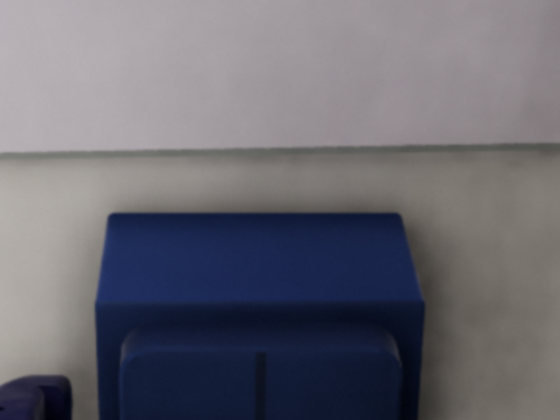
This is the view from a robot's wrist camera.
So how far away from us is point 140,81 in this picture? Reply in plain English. Point 140,81 sits about 14.4 cm away.
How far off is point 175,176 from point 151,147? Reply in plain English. They're about 0.6 cm apart.
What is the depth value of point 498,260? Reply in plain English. It's about 15.8 cm away.
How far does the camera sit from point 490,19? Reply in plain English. Depth: 14.3 cm.
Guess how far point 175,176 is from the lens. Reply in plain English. Looks like 15.2 cm.
